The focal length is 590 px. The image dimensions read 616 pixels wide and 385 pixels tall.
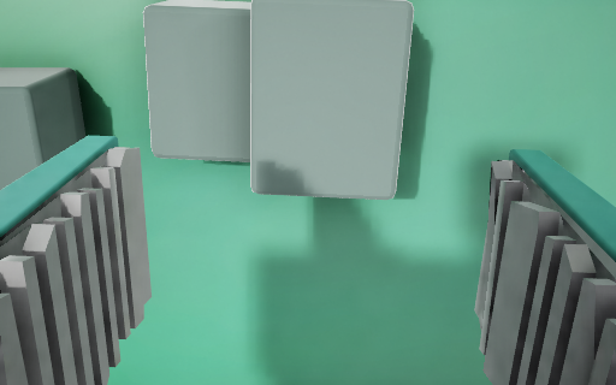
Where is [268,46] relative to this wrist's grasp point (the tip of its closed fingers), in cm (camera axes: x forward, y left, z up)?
(4.6, 0.9, 3.7)

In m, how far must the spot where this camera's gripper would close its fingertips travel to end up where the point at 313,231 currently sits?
0.105

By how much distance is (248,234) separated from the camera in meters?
0.187

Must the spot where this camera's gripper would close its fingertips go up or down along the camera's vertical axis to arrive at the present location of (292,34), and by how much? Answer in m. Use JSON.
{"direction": "up", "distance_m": 0.039}

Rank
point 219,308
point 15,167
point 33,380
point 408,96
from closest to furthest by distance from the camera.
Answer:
1. point 33,380
2. point 15,167
3. point 408,96
4. point 219,308

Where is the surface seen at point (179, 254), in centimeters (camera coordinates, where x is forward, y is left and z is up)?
(19.0, 4.2, -2.0)

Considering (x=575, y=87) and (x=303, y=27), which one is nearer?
(x=303, y=27)

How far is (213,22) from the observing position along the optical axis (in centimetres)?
13.8

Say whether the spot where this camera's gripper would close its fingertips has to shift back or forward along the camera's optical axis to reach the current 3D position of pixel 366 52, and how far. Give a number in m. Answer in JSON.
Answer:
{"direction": "forward", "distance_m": 0.046}

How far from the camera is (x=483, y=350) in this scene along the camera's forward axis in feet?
0.240

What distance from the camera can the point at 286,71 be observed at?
0.129 m

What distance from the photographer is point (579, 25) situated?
161 millimetres

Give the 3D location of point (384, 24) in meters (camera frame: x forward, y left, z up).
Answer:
(0.125, -0.016, 0.036)

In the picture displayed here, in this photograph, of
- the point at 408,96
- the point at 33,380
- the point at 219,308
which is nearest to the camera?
the point at 33,380

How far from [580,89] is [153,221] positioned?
5.28 inches

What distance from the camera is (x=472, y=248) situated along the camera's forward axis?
187 mm

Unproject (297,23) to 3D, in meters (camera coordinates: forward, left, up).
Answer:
(0.126, 0.002, 0.036)

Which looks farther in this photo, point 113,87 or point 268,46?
point 113,87

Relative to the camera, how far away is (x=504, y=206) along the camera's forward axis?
67mm

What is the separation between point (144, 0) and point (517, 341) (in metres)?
0.139

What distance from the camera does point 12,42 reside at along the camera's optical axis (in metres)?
0.167

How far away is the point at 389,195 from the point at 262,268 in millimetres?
67

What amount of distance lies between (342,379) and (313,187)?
0.315 feet

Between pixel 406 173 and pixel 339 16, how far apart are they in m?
0.066

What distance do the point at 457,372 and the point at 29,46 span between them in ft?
0.565

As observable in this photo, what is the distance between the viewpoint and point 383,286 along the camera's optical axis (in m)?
0.193
